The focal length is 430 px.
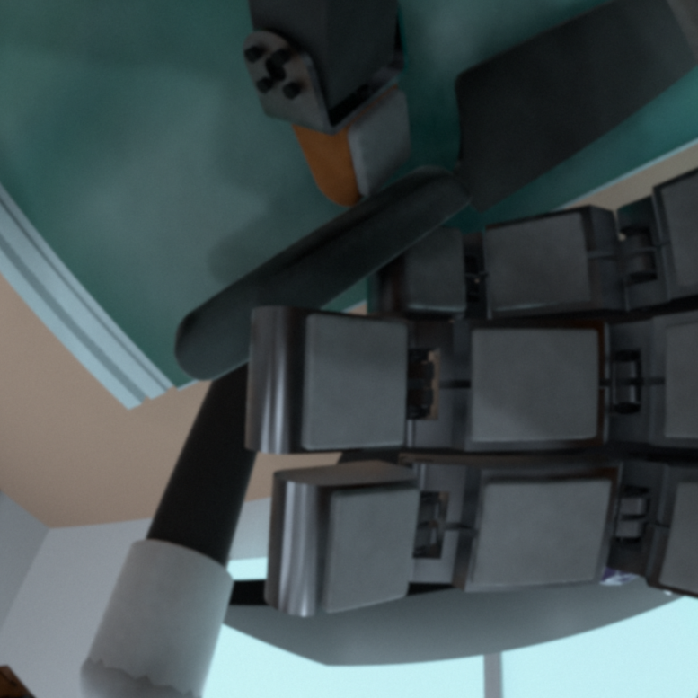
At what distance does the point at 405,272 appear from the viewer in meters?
0.124

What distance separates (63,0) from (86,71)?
0.118 ft

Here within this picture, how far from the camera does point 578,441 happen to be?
0.093m

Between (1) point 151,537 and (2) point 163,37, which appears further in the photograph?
(1) point 151,537

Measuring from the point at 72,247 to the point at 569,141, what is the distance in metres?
0.217

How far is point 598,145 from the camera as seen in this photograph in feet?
0.444

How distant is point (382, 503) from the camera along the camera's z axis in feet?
0.264

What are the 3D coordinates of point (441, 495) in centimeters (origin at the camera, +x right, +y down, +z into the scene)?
(2.6, 4.0, 11.1)

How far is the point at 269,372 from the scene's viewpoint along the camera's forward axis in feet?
0.265

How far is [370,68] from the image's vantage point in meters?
0.086

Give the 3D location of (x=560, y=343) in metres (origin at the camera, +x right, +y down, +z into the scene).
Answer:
(0.050, -0.001, 0.093)

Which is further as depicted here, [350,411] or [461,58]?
[461,58]

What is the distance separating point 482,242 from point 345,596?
116mm

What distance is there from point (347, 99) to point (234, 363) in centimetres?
7.9

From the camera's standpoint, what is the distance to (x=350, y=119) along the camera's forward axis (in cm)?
8.9

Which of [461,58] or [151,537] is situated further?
[151,537]

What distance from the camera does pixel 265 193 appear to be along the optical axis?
158mm
